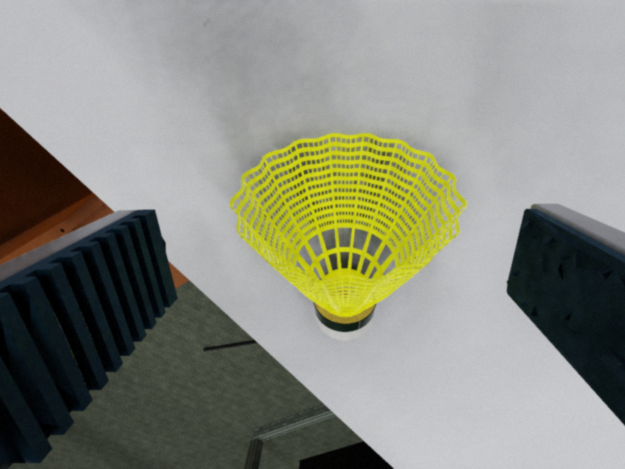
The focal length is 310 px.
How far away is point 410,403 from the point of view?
0.187 meters

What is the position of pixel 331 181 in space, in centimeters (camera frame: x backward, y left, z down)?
(-11.8, -0.8, -2.0)

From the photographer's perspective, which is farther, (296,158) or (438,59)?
(296,158)

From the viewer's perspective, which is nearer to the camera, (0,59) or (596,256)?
(596,256)

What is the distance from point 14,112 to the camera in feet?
0.386

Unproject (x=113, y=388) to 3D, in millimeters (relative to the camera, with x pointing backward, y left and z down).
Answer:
(-1246, 752, 587)

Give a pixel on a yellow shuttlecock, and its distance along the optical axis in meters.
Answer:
[344,321], 0.119 meters

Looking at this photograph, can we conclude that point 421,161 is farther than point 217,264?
No

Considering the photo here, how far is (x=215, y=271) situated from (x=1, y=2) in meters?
0.110

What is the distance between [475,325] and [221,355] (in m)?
1.108

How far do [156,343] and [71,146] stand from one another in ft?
3.764

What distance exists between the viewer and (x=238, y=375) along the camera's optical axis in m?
1.165

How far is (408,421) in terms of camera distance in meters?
0.196

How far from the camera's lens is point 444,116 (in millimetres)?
106

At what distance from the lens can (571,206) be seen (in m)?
0.118

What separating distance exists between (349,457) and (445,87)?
5.224 ft

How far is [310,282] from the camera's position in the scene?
0.243 feet

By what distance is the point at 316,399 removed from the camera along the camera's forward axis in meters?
1.210
